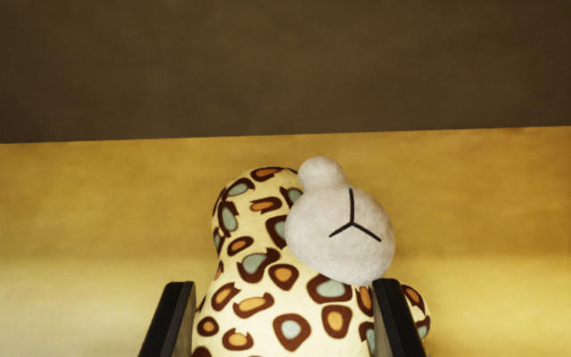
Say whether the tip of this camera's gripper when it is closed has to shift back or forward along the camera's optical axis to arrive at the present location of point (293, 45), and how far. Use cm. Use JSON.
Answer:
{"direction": "forward", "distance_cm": 3.3}

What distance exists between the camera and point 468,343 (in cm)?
16.5

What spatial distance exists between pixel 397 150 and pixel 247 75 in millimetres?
53

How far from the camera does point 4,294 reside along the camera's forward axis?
0.630ft

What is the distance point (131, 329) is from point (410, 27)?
0.114 meters

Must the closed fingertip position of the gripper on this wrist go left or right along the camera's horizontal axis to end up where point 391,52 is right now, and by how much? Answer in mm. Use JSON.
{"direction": "right", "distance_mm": 30}

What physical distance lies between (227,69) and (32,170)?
0.083 metres

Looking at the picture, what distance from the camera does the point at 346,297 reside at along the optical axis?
13.0cm

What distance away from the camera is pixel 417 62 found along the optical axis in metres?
0.177

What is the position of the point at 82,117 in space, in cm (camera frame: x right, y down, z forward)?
(-6.7, -2.0, 20.9)

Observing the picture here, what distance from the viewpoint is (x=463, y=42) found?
170 mm

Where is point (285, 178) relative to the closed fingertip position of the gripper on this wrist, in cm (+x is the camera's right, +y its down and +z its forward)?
(0.1, -3.1, 0.2)

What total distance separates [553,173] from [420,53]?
5.6cm

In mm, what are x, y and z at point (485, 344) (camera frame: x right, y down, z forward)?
(52, 43, 164)

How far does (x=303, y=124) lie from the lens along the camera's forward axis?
0.671 ft

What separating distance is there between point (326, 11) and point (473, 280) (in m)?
0.083

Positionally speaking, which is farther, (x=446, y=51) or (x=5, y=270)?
(x=5, y=270)

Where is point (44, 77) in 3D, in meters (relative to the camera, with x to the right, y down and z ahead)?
(-0.074, -0.031, 0.193)

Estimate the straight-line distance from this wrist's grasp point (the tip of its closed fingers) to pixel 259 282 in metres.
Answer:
0.016

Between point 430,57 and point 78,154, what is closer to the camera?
point 430,57

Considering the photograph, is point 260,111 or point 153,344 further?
point 260,111

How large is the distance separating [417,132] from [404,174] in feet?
0.055

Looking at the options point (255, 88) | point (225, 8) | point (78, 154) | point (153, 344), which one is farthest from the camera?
point (78, 154)

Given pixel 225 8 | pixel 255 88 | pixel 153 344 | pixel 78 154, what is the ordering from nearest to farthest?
pixel 153 344, pixel 225 8, pixel 255 88, pixel 78 154

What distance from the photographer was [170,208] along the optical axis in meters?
0.201

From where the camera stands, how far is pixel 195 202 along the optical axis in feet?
0.658

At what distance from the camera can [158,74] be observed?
0.189 metres
